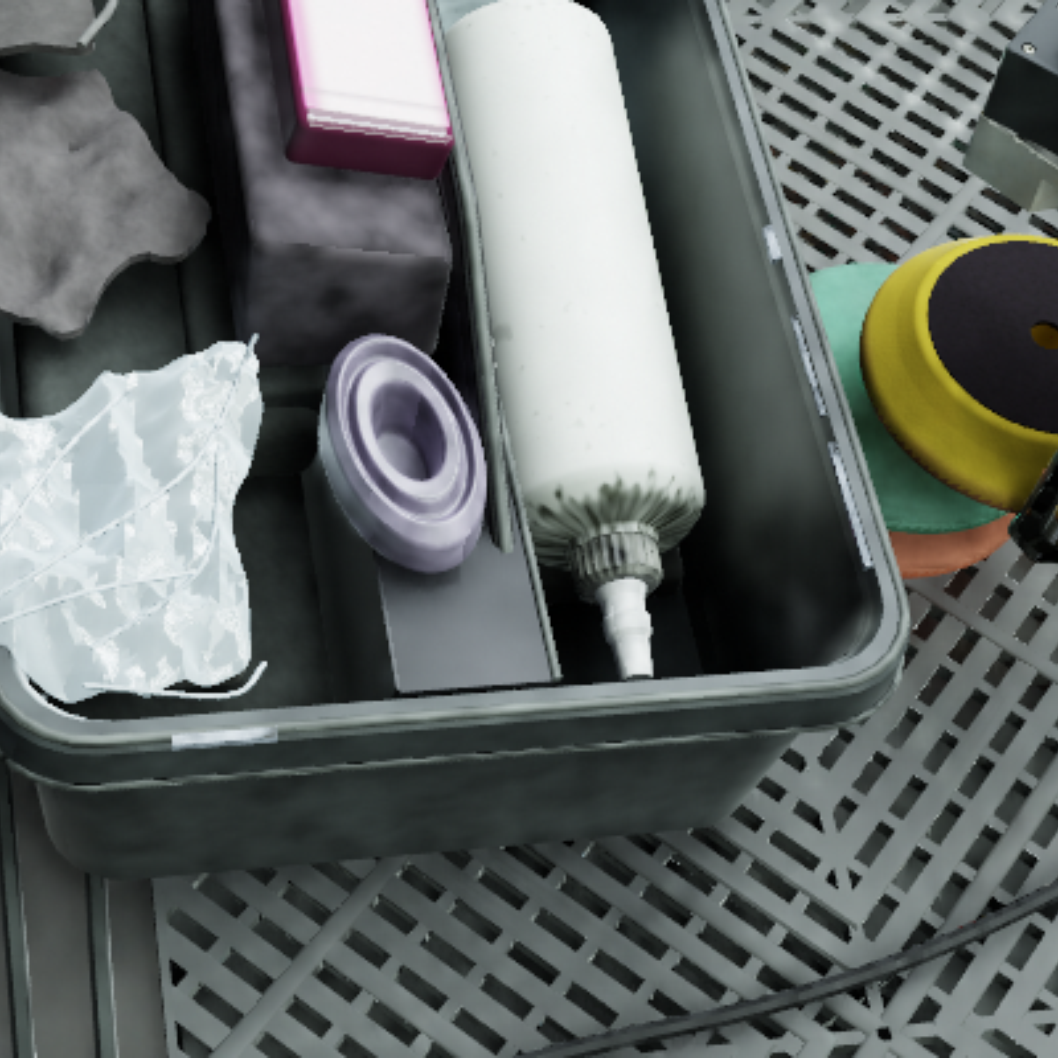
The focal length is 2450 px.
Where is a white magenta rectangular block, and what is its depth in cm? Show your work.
Position in the image: (337, 109)
Edge pixels: (275, 89), (444, 89)
Size in the image = 444 - 275 = 169 px
Actual size ≈ 4.3 cm
Depth = focal length * actual size / size in the image = 2450 * 4.3 / 169 = 62.3 cm
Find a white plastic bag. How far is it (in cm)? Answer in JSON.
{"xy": [173, 450], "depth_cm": 61.8}
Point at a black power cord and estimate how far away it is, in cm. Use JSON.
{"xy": [1009, 916], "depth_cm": 71.1}
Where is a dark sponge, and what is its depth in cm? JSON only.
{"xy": [294, 257], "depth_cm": 60.9}
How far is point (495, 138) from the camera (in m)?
0.75
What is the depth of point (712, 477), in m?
0.74
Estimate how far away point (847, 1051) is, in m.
0.69
